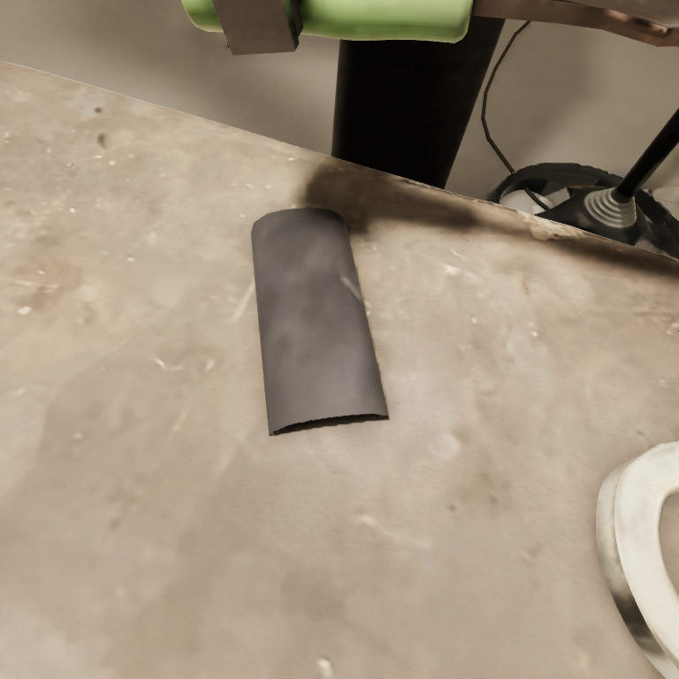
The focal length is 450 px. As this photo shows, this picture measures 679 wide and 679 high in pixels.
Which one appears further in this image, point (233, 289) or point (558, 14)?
point (233, 289)

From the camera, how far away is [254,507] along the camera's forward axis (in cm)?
17.8

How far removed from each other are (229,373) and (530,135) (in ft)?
4.104

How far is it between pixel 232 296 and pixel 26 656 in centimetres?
15.5

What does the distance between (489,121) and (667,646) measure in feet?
4.206

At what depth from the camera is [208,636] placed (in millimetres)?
156

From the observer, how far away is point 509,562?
6.93 inches

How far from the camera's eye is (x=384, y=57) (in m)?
0.475

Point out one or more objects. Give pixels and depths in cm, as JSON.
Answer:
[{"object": "dark grey curved sheet", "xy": [326, 372], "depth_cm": 19.1}]

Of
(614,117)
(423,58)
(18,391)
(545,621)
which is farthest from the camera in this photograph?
(614,117)

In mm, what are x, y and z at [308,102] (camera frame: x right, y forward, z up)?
(-81, 1178, 616)

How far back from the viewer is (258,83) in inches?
47.20

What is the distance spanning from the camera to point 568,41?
1.439m

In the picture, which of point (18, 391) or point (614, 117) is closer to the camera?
point (18, 391)

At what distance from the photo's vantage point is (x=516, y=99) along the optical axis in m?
1.262

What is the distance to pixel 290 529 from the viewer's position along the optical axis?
175 millimetres

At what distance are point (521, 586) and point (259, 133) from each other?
113.6 cm

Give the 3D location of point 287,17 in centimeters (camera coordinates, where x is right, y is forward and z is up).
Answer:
(-1.4, 12.4, 8.8)
